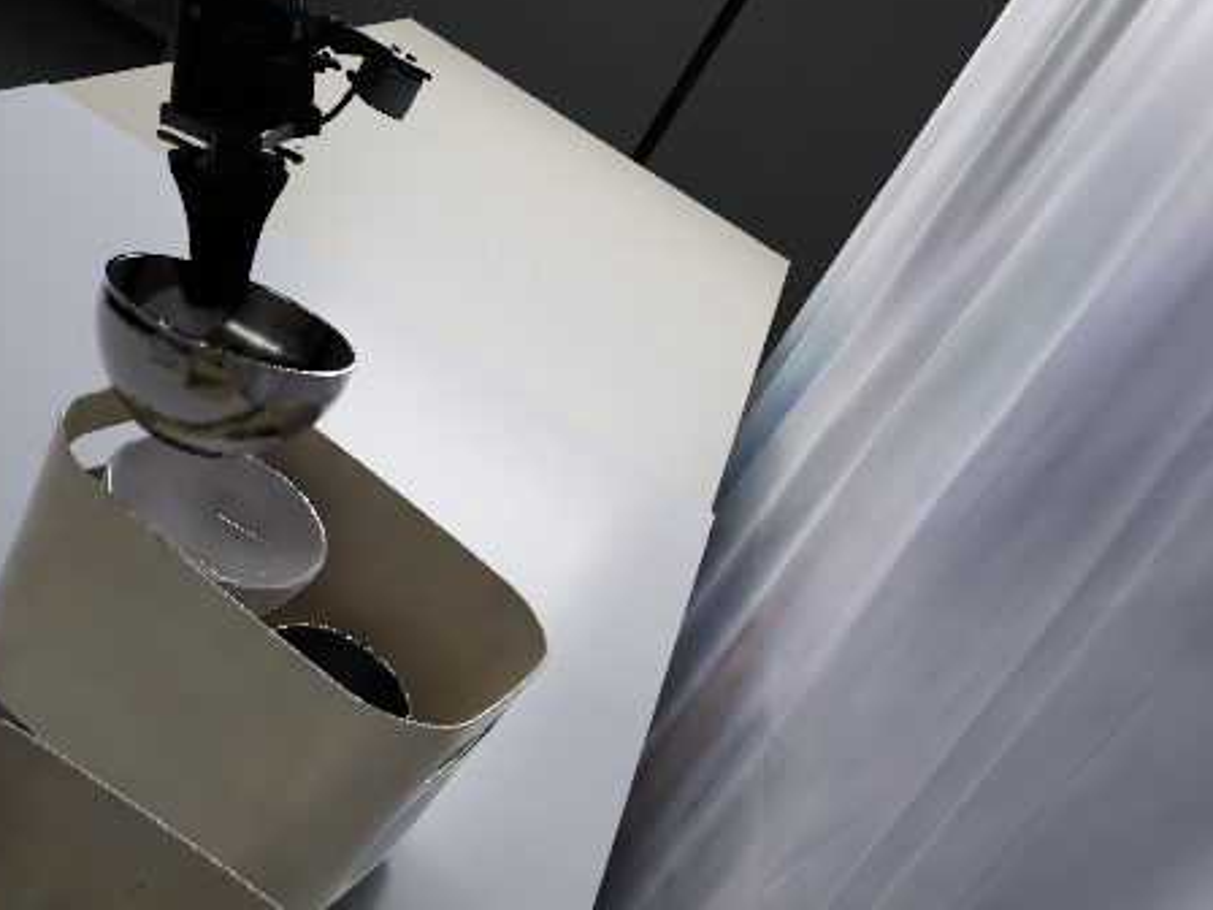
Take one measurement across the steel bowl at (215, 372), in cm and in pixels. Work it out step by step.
Physical span: about 10.8 cm
Opposite edges: (95, 325), (332, 404)
Span in pixels = sqrt((332 - 95)^2 + (404 - 325)^2) = 250 px
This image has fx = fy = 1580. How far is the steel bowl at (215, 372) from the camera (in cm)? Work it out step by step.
Depth = focal length * physical span / span in pixels = 1580 * 10.8 / 250 = 68.3 cm
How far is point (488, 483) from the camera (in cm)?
127.0
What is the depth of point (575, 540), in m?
1.27
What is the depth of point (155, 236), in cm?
132.9
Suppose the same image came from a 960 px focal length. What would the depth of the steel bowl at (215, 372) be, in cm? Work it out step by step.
Depth = focal length * physical span / span in pixels = 960 * 10.8 / 250 = 41.5 cm
